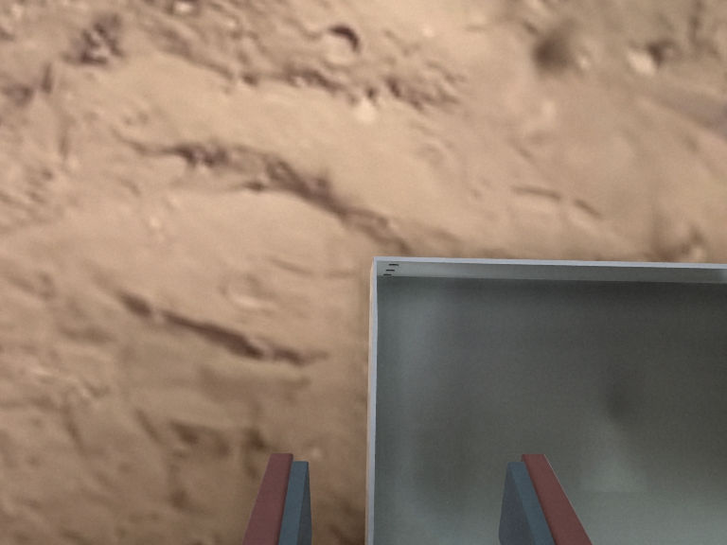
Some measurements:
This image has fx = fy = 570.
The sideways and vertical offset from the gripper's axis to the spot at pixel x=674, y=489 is 3.4 in right and 1.7 in down.
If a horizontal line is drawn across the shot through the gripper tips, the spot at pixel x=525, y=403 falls above it.
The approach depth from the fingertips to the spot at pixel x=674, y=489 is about 1.9 in.
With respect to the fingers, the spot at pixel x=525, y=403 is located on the right.
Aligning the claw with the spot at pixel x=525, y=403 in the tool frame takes 1.6 in right and 0.8 in down.
